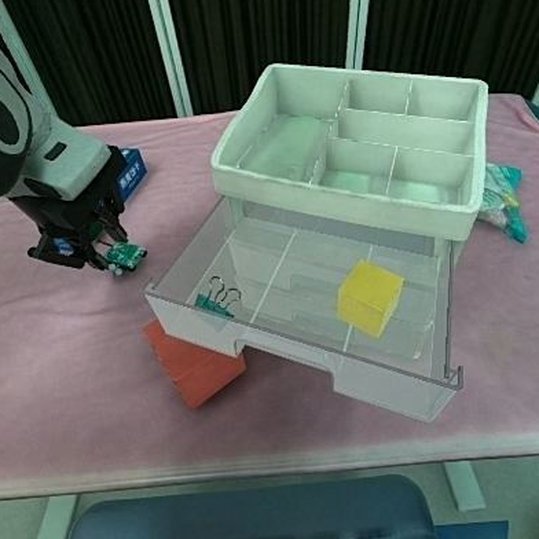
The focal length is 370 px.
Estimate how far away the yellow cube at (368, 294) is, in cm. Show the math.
Real size ≈ 4.8 cm
Edges: (352, 324), (383, 269)
Size in pixels = √((383 − 352)² + (324 − 269)²) = 63 px
Depth = focal length × real size / size in pixels = 370 × 4.8 / 63 = 28.2 cm
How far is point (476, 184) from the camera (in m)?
0.263
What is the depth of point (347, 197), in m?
0.276
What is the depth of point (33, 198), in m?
0.359
